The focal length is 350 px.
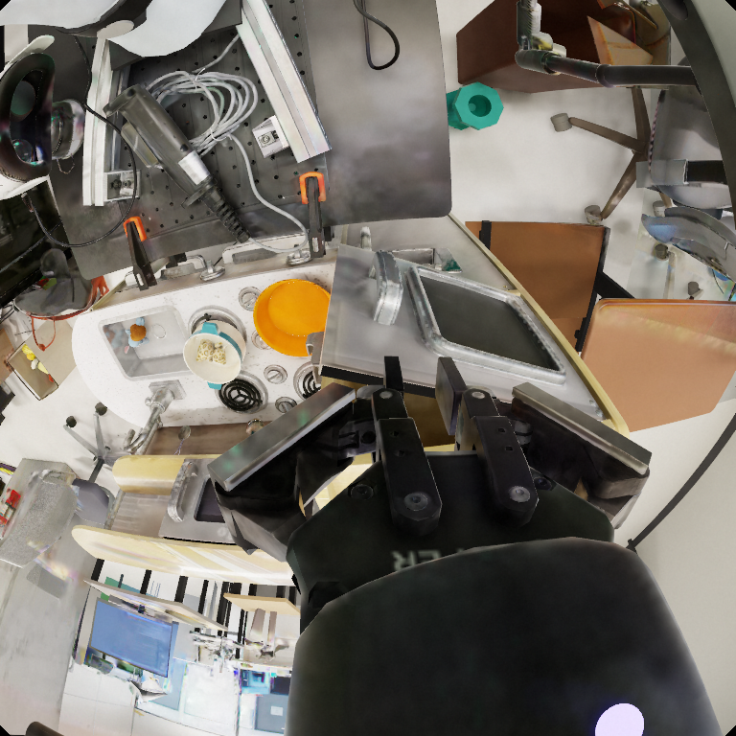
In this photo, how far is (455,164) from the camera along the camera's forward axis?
0.986 metres

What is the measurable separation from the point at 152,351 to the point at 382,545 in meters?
0.927

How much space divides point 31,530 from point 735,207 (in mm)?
2191

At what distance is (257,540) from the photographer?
83 mm

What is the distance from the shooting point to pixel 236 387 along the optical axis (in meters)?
0.775

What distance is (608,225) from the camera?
3.549ft

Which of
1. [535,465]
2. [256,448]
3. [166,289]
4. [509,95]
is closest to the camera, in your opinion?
[256,448]

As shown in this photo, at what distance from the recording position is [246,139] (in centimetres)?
34.6

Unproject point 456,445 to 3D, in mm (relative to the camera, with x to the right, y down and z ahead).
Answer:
(35, 31, 135)

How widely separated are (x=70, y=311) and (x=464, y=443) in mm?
1849

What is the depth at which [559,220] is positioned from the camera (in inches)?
42.84

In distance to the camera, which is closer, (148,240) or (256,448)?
(256,448)

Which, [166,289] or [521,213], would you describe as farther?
[521,213]

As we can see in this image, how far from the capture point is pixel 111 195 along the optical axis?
0.342m

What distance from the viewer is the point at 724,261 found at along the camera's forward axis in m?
0.447

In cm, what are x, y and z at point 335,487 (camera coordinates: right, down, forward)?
(-2.7, 10.2, 28.9)

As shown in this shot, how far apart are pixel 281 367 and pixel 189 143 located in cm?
51.2
